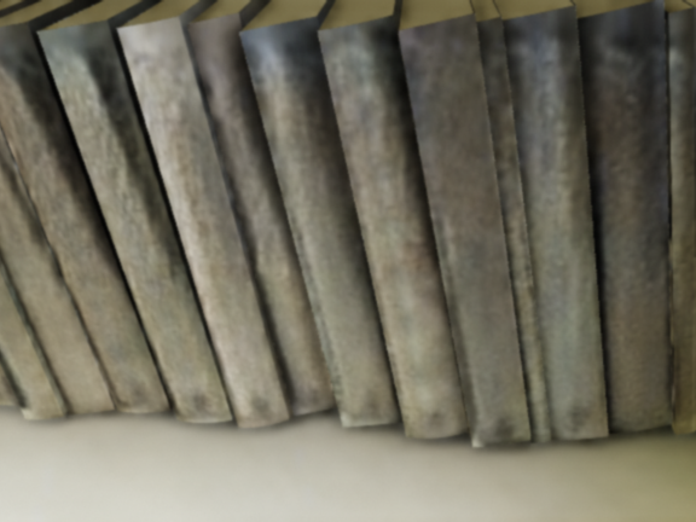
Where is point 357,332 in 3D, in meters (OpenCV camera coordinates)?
(0.005, 0.040, 0.404)

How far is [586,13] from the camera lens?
317 millimetres

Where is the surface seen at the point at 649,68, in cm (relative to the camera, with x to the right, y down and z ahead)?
(13.3, -8.5, 32.3)

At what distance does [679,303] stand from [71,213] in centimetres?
32.4

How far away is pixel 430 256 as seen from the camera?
14.45 inches

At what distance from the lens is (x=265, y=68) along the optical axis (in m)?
0.334

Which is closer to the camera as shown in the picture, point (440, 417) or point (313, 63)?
point (313, 63)

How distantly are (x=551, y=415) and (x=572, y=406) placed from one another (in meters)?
0.013

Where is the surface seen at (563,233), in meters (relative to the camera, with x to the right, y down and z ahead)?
(0.105, -0.013, 0.355)

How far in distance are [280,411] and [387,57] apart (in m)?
0.224

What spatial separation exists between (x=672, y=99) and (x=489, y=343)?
147 mm

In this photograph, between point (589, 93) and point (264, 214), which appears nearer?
point (589, 93)

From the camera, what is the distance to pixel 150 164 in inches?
14.24

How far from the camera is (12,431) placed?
17.65 inches

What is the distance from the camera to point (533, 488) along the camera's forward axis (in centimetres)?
39.3

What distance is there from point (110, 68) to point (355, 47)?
0.385 feet

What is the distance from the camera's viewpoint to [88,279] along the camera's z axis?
1.336 ft

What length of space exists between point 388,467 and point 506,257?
14.1 cm

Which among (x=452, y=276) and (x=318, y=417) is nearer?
(x=452, y=276)

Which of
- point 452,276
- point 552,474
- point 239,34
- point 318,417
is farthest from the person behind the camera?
point 318,417

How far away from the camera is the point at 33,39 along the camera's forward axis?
341 mm

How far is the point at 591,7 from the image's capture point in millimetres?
324

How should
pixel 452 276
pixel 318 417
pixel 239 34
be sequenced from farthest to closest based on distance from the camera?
1. pixel 318 417
2. pixel 452 276
3. pixel 239 34
